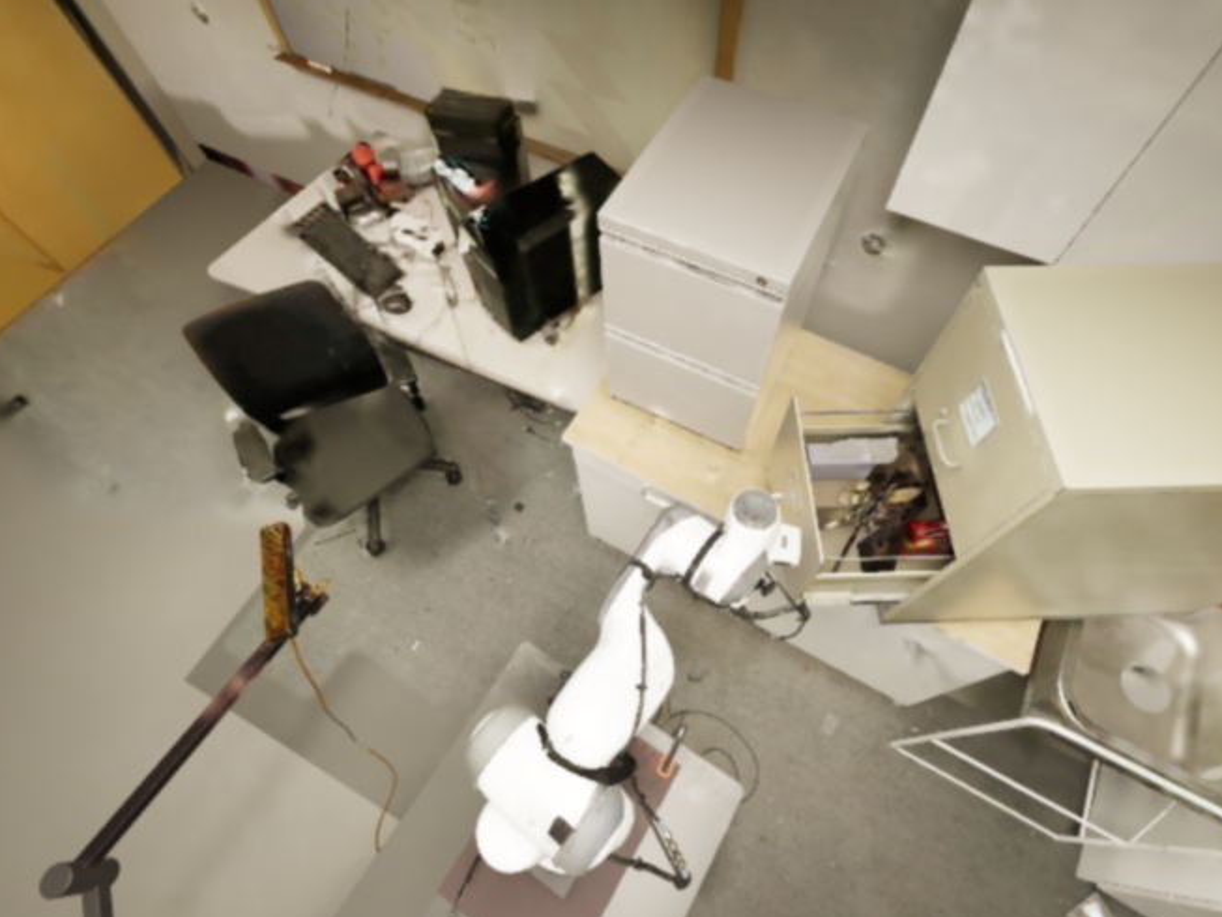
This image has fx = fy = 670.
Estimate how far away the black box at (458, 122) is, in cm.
191.5
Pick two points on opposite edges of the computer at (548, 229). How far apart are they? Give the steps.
Physical span ≈ 40.0 cm
Edge pixels: (525, 185), (585, 299)
Span in the image = √((585 − 525)² + (299 − 185)²) = 129 px
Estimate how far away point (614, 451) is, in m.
1.760
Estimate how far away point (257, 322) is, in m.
1.911
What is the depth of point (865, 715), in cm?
227.0
